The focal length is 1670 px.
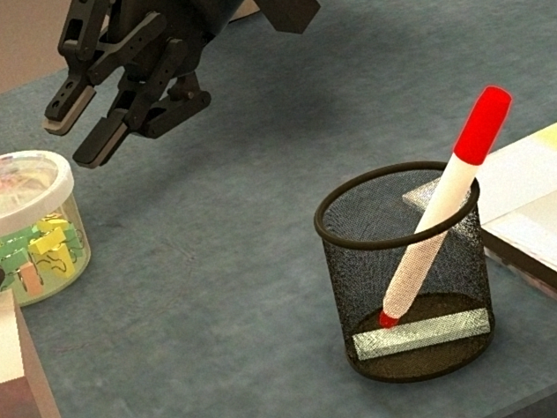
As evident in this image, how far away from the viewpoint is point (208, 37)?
1.153m

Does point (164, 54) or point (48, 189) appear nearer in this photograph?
point (48, 189)

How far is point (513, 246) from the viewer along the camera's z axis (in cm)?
92.9

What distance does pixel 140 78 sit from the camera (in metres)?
1.128

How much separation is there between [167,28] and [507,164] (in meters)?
0.249

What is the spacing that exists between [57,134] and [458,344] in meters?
0.332

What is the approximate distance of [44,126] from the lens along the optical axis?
1.089 metres

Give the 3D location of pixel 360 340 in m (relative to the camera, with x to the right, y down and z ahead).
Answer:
(0.044, 0.071, 0.902)

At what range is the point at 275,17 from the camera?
1.120 meters

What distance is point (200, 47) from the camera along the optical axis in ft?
3.764

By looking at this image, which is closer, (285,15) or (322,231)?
(322,231)

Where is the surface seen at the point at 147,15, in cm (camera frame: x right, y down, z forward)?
(-8.7, -12.9, 110.9)

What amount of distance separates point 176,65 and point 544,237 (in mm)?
314

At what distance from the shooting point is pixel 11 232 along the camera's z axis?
1023mm

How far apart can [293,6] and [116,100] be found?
13.6 centimetres

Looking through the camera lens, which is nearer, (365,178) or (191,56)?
(365,178)

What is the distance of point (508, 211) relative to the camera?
99.6 cm
